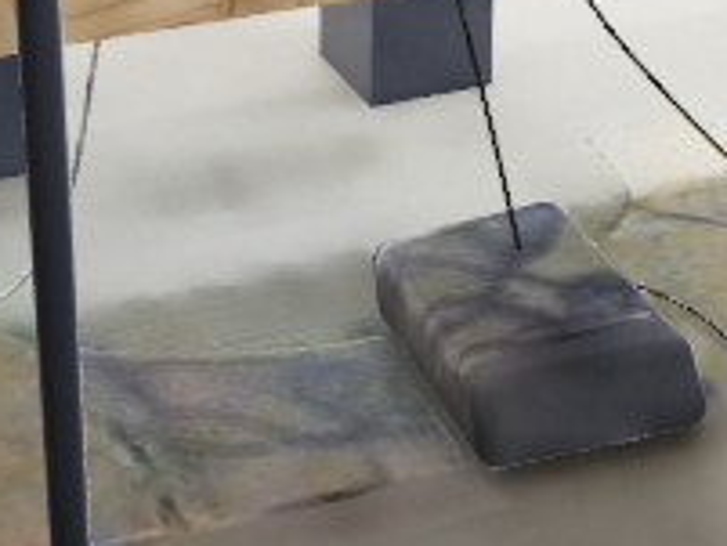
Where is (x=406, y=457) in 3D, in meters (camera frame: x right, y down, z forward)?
(0.036, 0.155, 2.297)

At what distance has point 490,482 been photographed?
7.434 ft

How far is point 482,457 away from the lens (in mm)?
2264

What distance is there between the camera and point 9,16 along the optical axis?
1.50 m

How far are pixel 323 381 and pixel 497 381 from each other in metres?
0.20

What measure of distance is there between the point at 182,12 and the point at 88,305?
99.7 centimetres

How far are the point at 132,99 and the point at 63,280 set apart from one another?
1398 mm

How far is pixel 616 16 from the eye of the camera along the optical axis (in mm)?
3053

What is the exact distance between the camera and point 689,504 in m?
2.24

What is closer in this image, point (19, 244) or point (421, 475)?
point (421, 475)

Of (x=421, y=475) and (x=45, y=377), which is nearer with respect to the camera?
(x=45, y=377)

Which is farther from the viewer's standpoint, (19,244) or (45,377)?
(19,244)

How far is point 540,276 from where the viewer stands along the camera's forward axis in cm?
239.8

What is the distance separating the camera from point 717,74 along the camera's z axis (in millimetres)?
2928

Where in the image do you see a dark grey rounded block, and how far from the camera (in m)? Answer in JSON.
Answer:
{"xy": [551, 320], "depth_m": 2.335}

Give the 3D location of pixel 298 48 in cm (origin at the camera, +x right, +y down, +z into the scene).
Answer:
(-7.1, -24.6, 297.8)

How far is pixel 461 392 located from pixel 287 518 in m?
0.18

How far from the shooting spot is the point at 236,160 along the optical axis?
9.032 ft
